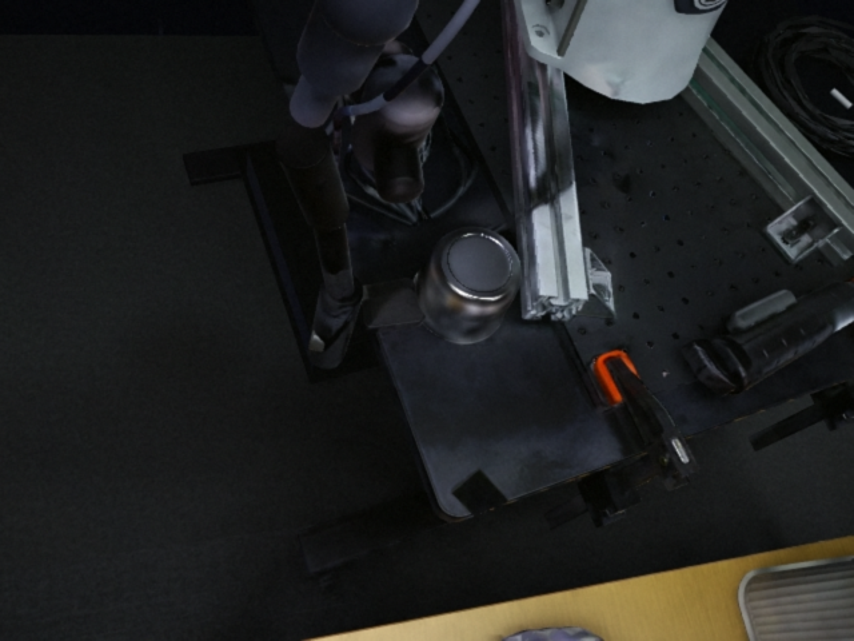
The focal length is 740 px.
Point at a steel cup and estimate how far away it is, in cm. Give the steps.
Location: (458, 305)
Edge pixels: (438, 337), (493, 232)
Span in pixels = √((493 − 438)² + (337 − 232)²) = 119 px
Physical span ≈ 8.9 cm
Depth = focal length × physical span ÷ span in pixels = 740 × 8.9 ÷ 119 = 55.3 cm
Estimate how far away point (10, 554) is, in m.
1.161
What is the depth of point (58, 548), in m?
1.180
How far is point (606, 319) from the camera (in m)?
0.584
